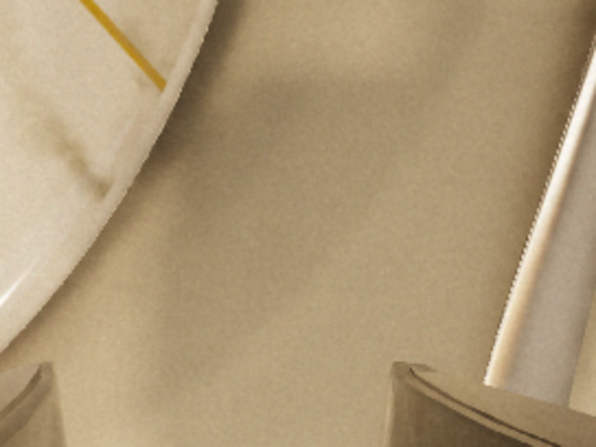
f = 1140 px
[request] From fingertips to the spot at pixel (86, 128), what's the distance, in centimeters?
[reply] 6.9 cm
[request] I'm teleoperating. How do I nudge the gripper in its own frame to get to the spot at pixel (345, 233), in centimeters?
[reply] Right: 2.5 cm / down: 1.5 cm / forward: 8.6 cm
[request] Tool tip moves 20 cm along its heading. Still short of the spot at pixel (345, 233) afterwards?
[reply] No
